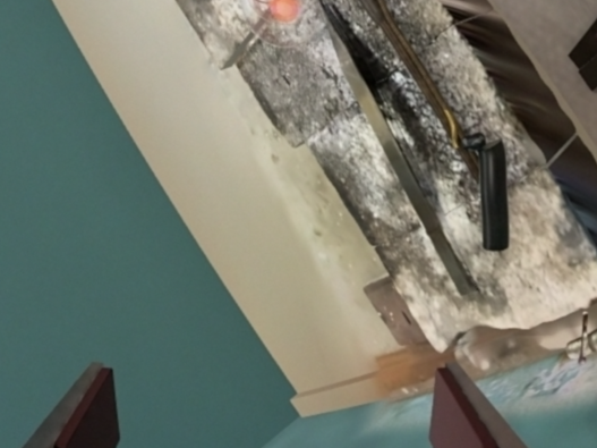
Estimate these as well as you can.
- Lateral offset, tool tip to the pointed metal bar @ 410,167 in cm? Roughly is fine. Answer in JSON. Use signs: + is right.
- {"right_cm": 9}
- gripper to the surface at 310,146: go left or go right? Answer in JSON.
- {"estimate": "right"}
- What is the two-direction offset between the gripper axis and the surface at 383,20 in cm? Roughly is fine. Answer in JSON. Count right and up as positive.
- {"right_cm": 7, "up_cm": 13}
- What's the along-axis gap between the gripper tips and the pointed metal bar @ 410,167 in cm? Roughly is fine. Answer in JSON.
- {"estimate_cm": 26}
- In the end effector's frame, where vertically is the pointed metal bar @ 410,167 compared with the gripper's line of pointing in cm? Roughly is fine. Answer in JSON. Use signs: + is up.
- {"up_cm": 4}
